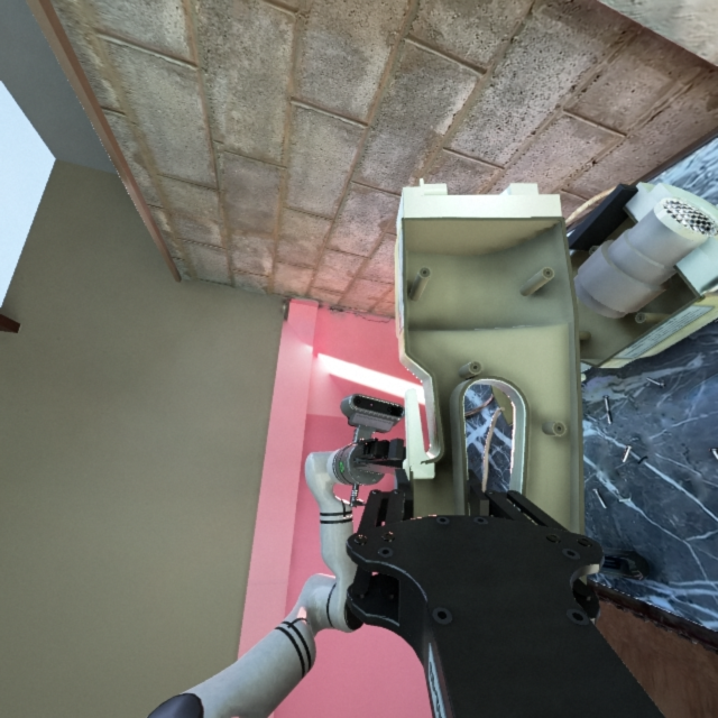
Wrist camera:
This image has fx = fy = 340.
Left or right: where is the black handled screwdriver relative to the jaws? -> right
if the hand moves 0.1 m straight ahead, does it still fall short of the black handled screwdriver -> no
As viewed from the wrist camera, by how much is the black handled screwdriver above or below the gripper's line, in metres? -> 0.100 down
